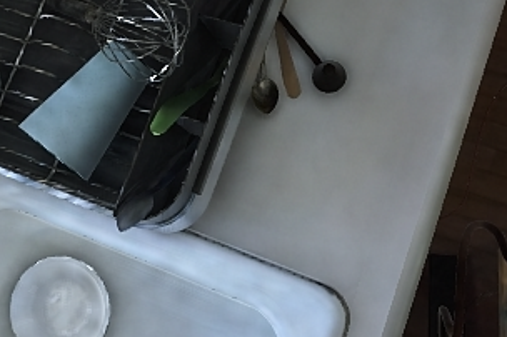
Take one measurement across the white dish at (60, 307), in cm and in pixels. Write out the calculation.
Actual span ≈ 13.4 cm
Opposite edges: (10, 310), (107, 310)
Span in pixels = 107 − 10 = 97 px
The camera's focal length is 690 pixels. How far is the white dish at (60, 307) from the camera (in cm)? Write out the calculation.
Distance from the camera = focal length × actual span / span in pixels = 690 × 13.4 / 97 = 95.3 cm
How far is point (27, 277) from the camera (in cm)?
92.2
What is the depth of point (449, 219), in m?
1.53
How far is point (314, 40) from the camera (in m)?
0.76
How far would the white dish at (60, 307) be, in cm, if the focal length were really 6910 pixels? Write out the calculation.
Distance from the camera = focal length × actual span / span in pixels = 6910 × 13.4 / 97 = 954.6 cm
